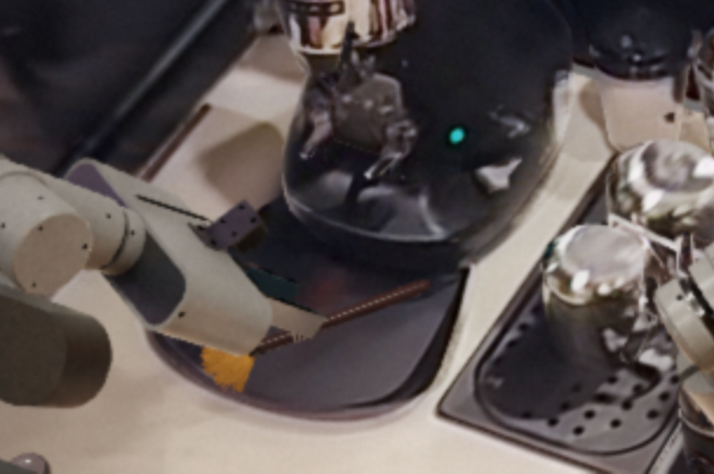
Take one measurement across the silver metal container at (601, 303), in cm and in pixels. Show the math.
Physical size ≈ 10.7 cm
Edges: (596, 225), (606, 370)
Size in the image = √((606 - 596)² + (370 - 225)²) = 145 px
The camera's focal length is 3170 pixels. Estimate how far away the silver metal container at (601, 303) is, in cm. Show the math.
Depth = focal length × physical size / size in the image = 3170 × 10.7 / 145 = 233.9 cm
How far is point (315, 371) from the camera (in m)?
2.343
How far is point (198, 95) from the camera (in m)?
2.479
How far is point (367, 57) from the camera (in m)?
2.368
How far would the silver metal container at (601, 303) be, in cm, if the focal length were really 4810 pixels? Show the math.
Depth = focal length × physical size / size in the image = 4810 × 10.7 / 145 = 354.9 cm
